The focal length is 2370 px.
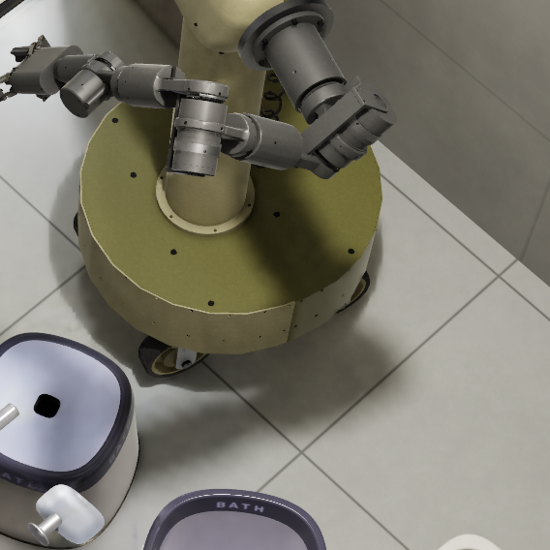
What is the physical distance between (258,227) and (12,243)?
2.025 feet

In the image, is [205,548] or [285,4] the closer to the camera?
[285,4]

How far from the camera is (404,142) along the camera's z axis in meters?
5.05

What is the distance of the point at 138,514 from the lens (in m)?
4.63

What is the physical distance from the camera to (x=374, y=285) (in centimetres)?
493.8

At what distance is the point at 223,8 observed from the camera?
381.3cm

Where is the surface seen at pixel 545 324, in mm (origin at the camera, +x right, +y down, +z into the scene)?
(564, 104, 4931)

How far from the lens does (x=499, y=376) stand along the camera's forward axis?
191.30 inches

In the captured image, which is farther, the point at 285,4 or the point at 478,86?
the point at 478,86

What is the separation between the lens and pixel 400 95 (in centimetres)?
493.8

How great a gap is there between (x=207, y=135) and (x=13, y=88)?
0.55 m

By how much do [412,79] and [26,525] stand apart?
1.21m

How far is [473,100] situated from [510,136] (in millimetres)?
104

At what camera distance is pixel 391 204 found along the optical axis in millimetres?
5041

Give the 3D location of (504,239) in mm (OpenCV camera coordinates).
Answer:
(483, -75, 4993)

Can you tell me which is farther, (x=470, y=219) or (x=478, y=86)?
(x=470, y=219)

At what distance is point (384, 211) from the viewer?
16.506 ft
